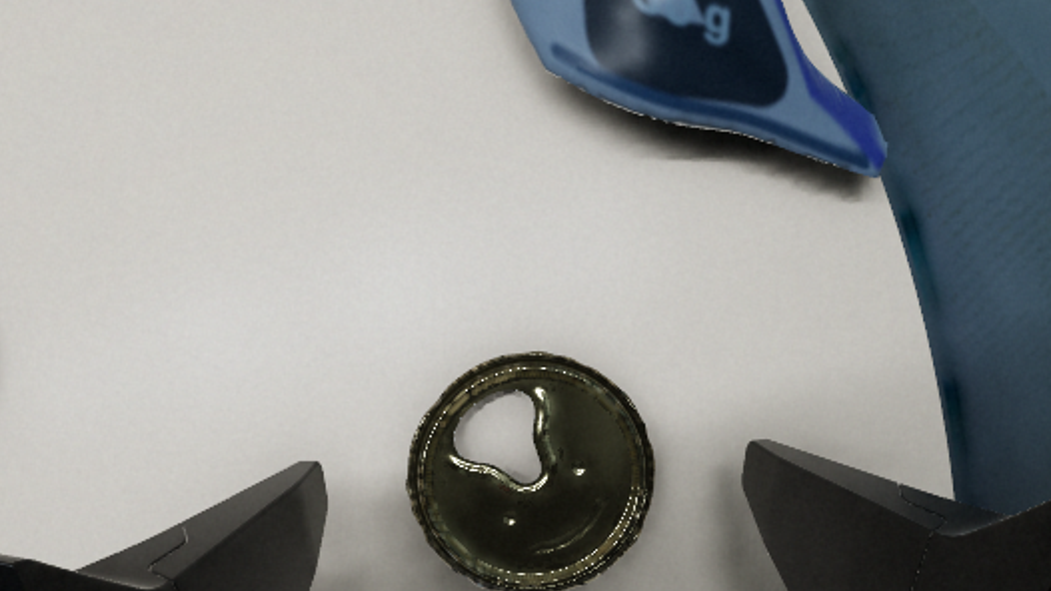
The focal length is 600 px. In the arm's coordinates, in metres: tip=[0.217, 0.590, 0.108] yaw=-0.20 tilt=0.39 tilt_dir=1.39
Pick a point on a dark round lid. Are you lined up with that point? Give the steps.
Dark round lid: pixel (558, 554)
Where the gripper would land: (533, 470)
Gap right in the picture ≈ 0.005 m
Gap up in the picture ≈ -0.018 m
Picture right, in the arm's axes = (cos(yaw), sin(yaw)) = (cos(-0.20), sin(-0.20)) = (0.980, -0.199)
Picture up, in the arm's axes = (-sin(yaw), cos(yaw)) = (0.199, 0.980)
Move = gap right × picture right + gap up × picture up = 0.005 × (0.980, -0.199) + (-0.018) × (0.199, 0.980) = (0.001, -0.019) m
New position = tip + move = (0.217, 0.590) + (0.001, -0.019) = (0.218, 0.571) m
Length of the move = √(0.001² + (-0.019)²) = 0.019 m
Lined up (within 0.02 m)? 0.019 < 0.02, so yes
